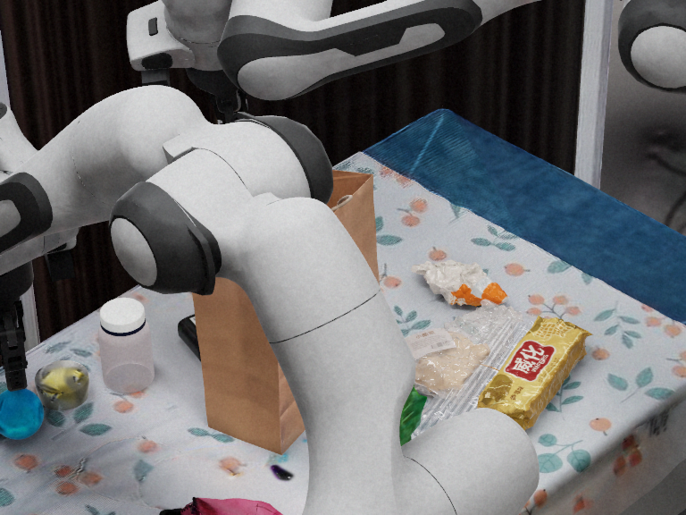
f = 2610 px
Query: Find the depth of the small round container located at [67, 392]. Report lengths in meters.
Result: Estimated at 2.98 m.
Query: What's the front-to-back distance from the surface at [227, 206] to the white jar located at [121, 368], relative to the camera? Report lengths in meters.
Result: The white jar located at [121, 368] sits 0.69 m further back.
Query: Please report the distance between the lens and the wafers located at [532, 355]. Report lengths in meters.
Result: That's 2.98 m.
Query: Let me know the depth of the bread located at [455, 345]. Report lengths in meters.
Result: 2.99 m.
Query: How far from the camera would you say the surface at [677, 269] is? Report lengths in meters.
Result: Looks like 3.17 m.
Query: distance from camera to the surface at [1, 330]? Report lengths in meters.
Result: I'd say 2.84 m.
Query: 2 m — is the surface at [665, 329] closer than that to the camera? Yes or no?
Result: No
